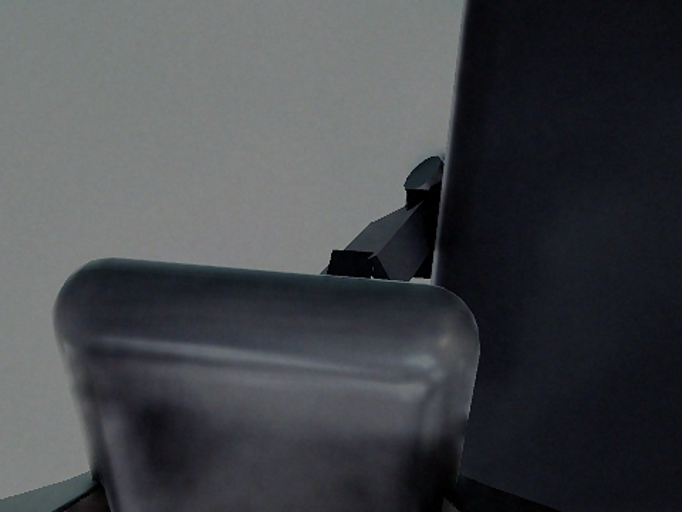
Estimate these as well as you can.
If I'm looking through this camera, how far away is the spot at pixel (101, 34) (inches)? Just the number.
32.6
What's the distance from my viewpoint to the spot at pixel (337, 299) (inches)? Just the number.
4.9
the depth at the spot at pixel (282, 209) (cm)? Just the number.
93.9
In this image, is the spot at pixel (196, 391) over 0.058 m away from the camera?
yep
